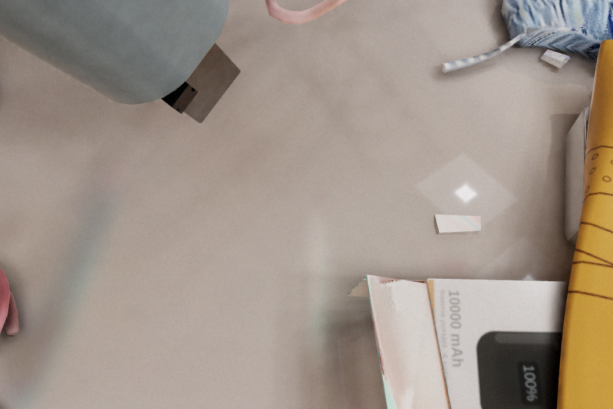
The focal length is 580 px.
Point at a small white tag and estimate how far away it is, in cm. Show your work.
Position in the image: (463, 222)
Edges: (436, 223), (480, 223)
Size in pixels = 480 - 436 = 44 px
Physical size ≈ 2.8 cm
Depth = focal length * physical size / size in pixels = 580 * 2.8 / 44 = 36.9 cm
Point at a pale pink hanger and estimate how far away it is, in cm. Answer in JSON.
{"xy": [271, 2], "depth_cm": 27.6}
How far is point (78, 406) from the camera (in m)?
0.30
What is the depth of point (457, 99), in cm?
43.1
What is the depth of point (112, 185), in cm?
37.9
